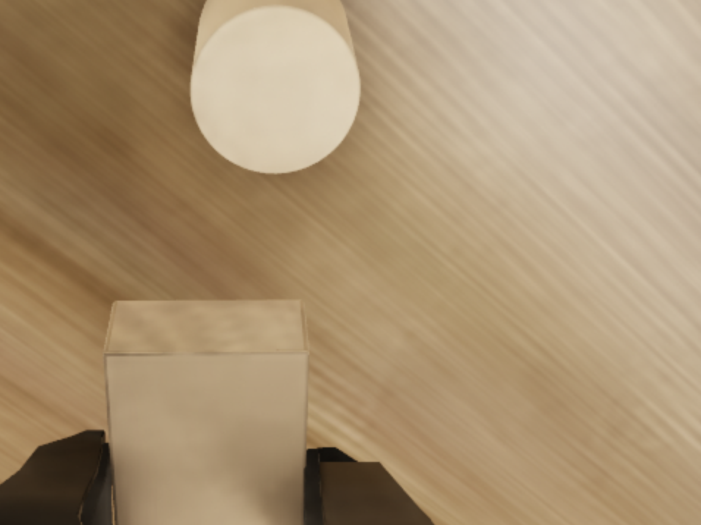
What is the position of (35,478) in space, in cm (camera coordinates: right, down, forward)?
(-4.4, 3.1, 16.0)

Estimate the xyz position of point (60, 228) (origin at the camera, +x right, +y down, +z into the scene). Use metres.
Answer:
(-0.059, -0.007, 0.232)

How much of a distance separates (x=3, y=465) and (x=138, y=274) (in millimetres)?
61

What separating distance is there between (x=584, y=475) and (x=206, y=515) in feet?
0.41

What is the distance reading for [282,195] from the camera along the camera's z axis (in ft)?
0.76

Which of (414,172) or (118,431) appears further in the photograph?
(414,172)

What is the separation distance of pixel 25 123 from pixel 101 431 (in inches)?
2.91

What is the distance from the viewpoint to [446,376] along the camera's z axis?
257 millimetres

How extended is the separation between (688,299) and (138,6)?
13.0 centimetres

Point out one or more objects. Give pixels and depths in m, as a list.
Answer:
- wooden cylinder (294, 81): 0.188 m

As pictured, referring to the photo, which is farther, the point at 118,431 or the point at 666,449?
the point at 666,449

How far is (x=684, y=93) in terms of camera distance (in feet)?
0.75

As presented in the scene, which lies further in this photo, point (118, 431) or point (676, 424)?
point (676, 424)

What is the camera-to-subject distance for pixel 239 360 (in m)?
0.16

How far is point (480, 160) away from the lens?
0.23m

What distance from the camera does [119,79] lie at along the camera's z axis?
0.713 ft

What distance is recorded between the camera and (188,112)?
0.727ft

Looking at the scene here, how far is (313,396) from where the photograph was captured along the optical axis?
0.26 meters
